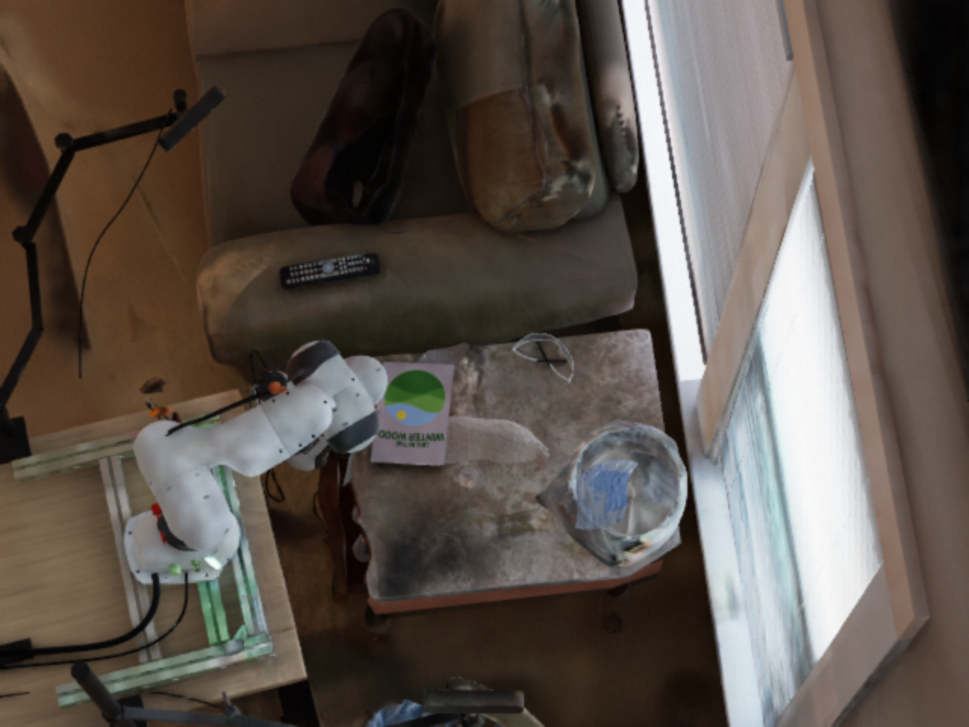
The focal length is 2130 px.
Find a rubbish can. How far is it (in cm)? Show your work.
Position in the image: (648, 444)
Opposite edges: (579, 545), (669, 437)
Apparent size = sqrt((669 - 579)**2 + (545 - 437)**2) = 141 px
True size ~ 27.5 cm
Depth = focal length * true size / apparent size = 2130 * 27.5 / 141 = 415.4 cm
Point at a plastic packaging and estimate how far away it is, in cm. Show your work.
Position in the image: (595, 496)
Opposite edges: (577, 488), (626, 500)
Apparent size = sqrt((626 - 577)**2 + (500 - 488)**2) = 50 px
True size ~ 10.1 cm
Depth = focal length * true size / apparent size = 2130 * 10.1 / 50 = 430.3 cm
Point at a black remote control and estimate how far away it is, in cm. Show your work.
Position in the image: (288, 274)
Opposite edges: (280, 278), (380, 263)
Apparent size = sqrt((380 - 280)**2 + (278 - 263)**2) = 101 px
True size ~ 20.9 cm
Depth = focal length * true size / apparent size = 2130 * 20.9 / 101 = 440.8 cm
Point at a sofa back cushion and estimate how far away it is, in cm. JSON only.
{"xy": [503, 81], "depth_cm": 446.1}
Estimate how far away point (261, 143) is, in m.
4.837
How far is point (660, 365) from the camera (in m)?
5.104
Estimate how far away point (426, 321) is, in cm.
443.8
